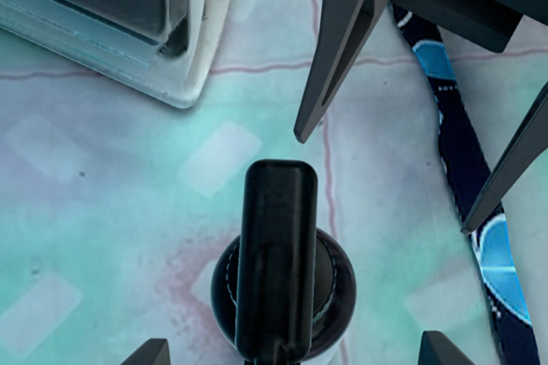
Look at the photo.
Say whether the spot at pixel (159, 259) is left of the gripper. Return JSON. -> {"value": true}
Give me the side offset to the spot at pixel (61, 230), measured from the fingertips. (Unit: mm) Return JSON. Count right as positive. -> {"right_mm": -109}
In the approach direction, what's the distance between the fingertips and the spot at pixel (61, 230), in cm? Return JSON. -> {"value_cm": 17.7}
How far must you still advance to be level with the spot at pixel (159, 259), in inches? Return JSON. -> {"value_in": 6.6}
